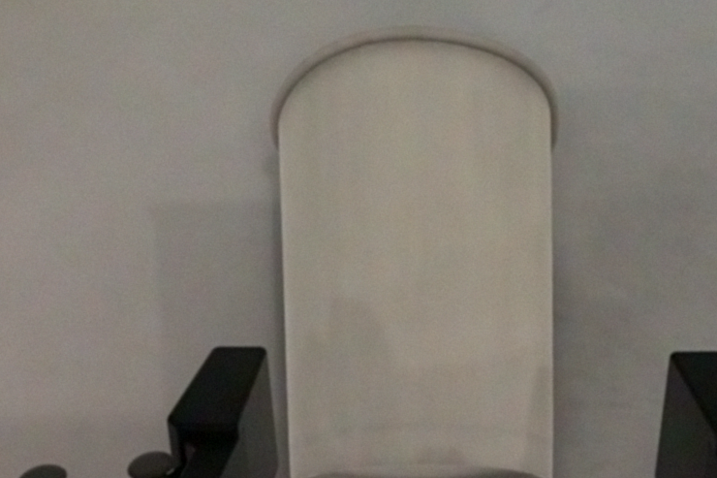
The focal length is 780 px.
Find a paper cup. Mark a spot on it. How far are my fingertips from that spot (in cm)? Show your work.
Where the fingertips would meet: at (466, 417), depth ≈ 10.2 cm
Paper cup: at (420, 336), depth ≈ 13.7 cm
Ahead = object depth - fingertip depth = 13.7 - 10.2 = 3.5 cm
Right of the fingertips ≈ -0.6 cm
Down from the fingertips ≈ -0.6 cm
Straight-line distance = sqrt(ahead^2 + right^2 + down^2) = sqrt(3.5^2 + (-0.6)^2 + (-0.6)^2) = 3.6 cm
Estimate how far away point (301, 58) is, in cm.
24.6
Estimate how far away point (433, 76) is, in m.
0.155
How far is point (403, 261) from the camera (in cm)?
14.2
